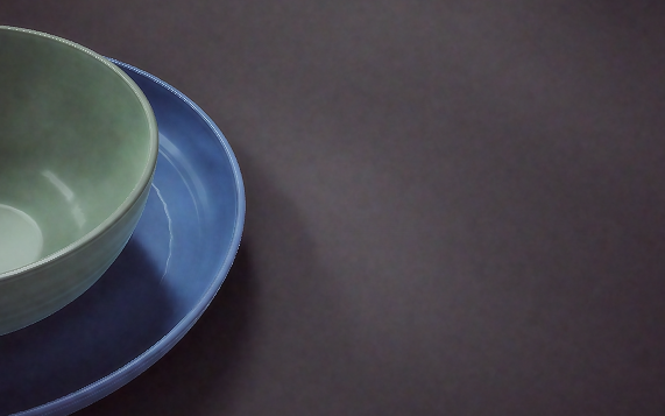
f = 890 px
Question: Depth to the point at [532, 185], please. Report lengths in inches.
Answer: 15.7

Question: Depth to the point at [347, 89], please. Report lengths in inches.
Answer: 17.2

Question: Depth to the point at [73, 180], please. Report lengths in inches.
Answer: 13.4

